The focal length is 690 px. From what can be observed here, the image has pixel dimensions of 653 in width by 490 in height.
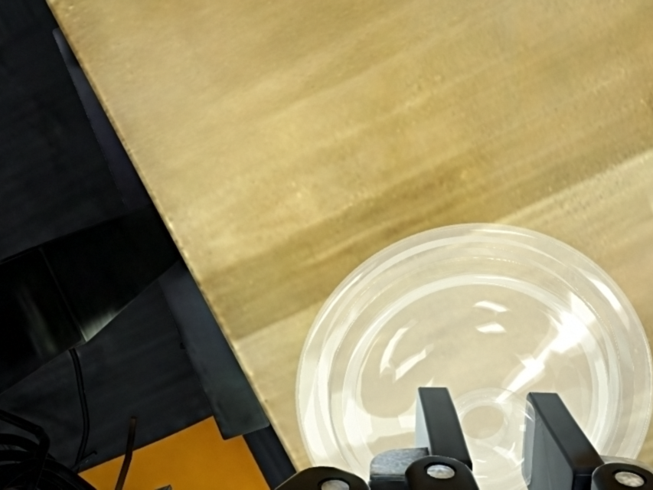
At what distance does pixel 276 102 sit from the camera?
0.787 feet

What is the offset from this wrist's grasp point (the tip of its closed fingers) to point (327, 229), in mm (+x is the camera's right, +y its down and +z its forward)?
(-38, -49, 84)

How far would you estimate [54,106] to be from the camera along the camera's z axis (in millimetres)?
998

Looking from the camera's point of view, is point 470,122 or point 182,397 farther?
point 182,397

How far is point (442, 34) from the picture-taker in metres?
0.231

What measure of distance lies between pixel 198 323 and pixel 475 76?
0.788 meters

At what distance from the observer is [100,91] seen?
244mm

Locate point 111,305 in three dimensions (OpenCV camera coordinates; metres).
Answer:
(-0.212, 0.059, 0.690)

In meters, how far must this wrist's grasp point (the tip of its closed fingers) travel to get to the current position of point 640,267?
0.112

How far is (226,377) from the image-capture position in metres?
0.980

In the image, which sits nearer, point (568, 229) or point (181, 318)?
point (568, 229)

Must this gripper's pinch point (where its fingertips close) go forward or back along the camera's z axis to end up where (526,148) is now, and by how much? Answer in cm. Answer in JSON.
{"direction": "forward", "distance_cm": 7.3}

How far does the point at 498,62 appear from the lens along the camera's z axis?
0.231m

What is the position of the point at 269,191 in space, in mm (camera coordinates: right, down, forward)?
(-20, -19, 246)

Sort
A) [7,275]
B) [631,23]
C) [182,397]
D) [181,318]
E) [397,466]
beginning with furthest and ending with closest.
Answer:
[182,397]
[181,318]
[7,275]
[631,23]
[397,466]

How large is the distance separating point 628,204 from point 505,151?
4.7 centimetres

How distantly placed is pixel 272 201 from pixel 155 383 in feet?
2.904

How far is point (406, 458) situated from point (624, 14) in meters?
0.171

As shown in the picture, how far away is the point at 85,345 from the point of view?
41.90 inches

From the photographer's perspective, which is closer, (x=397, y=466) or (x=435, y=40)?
(x=397, y=466)

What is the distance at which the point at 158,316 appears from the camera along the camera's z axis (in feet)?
3.431

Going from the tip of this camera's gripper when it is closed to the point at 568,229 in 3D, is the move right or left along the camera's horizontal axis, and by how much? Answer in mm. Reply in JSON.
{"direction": "right", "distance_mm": 47}

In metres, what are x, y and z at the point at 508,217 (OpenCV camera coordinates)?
(0.064, -0.010, 0.241)

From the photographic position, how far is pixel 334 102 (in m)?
0.238

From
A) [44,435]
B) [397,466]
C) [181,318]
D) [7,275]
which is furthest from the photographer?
[181,318]

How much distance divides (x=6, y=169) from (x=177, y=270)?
12.05 inches

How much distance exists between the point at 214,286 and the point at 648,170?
0.158 meters
